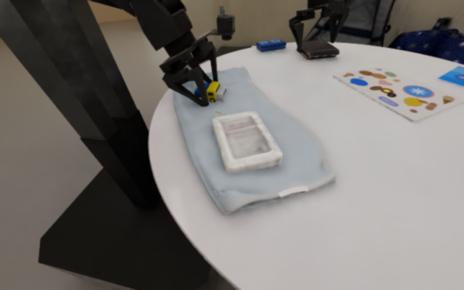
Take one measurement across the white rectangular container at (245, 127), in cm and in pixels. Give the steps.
Real size ≈ 7.7 cm
Opposite edges: (219, 147), (272, 137)
Size in the image = √((272 - 219)² + (147 - 137)²) = 54 px
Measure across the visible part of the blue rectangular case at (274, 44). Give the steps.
Real size ≈ 9.9 cm
Opposite edges: (256, 47), (286, 43)
Size in the image = √((286 - 256)² + (47 - 43)²) = 30 px
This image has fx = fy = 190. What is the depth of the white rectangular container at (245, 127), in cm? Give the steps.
Depth = focal length × real size / size in the image = 190 × 7.7 / 54 = 27.1 cm
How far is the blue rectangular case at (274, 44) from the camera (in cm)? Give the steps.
Depth = focal length × real size / size in the image = 190 × 9.9 / 30 = 62.7 cm
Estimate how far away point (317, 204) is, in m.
0.229
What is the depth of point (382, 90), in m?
0.412
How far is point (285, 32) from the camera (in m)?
1.309
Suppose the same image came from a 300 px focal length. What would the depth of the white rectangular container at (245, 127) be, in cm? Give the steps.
Depth = focal length × real size / size in the image = 300 × 7.7 / 54 = 42.8 cm
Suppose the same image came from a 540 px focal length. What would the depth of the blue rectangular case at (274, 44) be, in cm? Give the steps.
Depth = focal length × real size / size in the image = 540 × 9.9 / 30 = 178.2 cm
